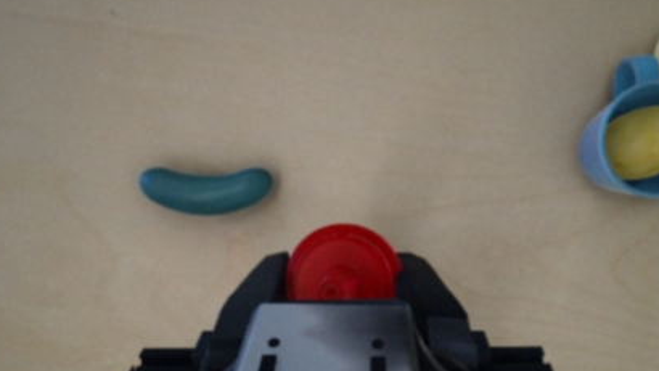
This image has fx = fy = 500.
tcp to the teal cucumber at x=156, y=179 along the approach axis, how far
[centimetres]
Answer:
Approximately 11.2 cm.
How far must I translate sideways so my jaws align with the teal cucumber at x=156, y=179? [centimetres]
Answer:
10.3 cm left or so.
